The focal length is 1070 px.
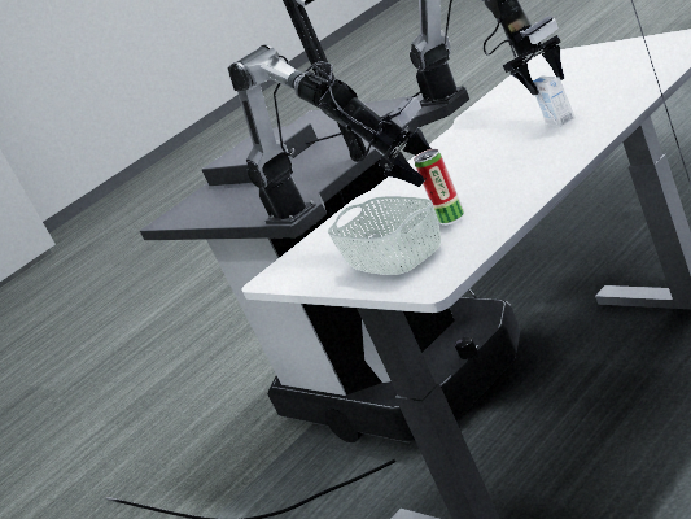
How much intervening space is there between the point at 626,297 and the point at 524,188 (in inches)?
41.34

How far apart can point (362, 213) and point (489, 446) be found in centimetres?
88.1

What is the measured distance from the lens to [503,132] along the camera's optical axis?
2481mm

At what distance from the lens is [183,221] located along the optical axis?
284.0 centimetres

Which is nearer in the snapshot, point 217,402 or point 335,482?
point 335,482

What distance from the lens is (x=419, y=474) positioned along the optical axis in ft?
9.059

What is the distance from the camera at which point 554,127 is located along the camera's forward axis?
2.374 m

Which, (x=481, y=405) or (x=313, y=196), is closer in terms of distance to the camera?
(x=313, y=196)

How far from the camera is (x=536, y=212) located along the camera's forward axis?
6.603ft

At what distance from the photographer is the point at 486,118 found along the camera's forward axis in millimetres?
2625

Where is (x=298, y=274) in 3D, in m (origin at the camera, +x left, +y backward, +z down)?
(0.097, -2.228, 0.031)

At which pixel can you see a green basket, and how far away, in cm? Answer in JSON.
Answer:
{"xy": [349, 251], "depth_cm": 205.6}

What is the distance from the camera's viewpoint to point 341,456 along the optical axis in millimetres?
2993

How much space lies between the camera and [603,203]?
3.740 metres

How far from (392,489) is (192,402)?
1142 mm

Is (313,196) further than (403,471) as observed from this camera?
No

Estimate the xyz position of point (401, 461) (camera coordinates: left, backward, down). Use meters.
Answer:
(-0.149, -2.848, 0.537)

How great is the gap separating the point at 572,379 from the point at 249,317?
36.51 inches
